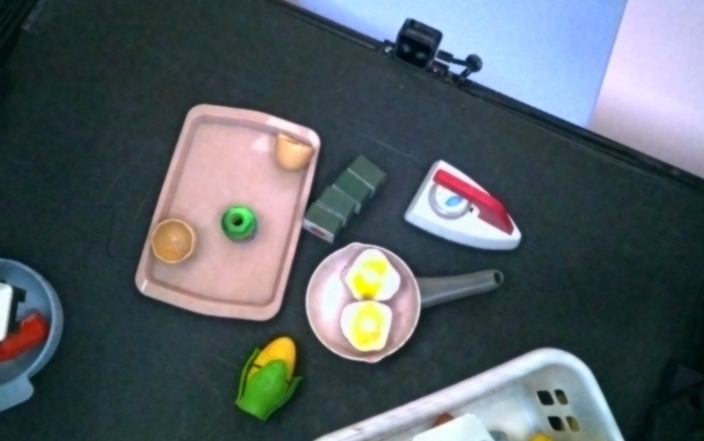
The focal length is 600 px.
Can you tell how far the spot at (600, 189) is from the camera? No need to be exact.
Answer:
About 27 inches.
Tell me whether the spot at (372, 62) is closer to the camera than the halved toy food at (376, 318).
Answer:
No.
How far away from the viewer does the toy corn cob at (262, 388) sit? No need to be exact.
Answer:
About 22 inches.
